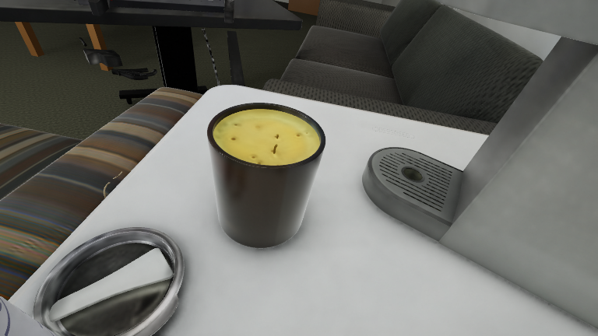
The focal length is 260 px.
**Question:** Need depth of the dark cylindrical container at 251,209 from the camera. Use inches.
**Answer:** 7.9 inches

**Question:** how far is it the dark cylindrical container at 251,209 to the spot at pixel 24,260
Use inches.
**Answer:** 9.6 inches

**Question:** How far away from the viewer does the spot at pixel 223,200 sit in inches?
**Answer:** 8.3 inches

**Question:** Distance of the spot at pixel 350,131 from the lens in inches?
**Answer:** 16.4 inches

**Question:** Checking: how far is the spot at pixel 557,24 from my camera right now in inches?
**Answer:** 6.0 inches

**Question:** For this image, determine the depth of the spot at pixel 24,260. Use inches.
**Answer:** 10.1 inches

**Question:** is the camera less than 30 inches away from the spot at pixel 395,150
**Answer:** yes

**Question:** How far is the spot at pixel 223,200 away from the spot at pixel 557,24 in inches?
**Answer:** 9.5 inches

